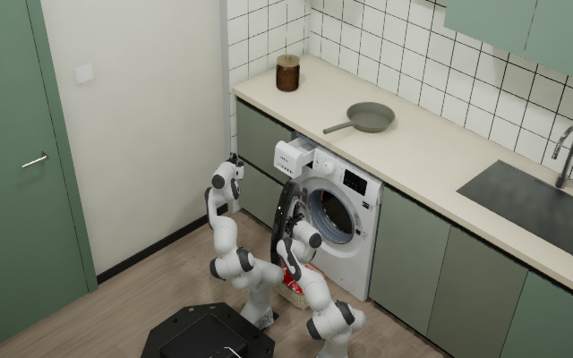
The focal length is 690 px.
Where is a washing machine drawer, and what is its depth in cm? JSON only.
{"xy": [292, 154], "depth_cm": 355.0}
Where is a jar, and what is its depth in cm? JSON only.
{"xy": [285, 69], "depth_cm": 378.0}
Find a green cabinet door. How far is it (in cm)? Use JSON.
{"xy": [484, 272], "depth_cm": 309.1}
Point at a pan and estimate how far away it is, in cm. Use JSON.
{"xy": [367, 111], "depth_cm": 371.1}
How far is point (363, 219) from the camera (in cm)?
354.2
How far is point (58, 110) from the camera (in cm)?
316.8
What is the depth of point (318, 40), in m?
4.136
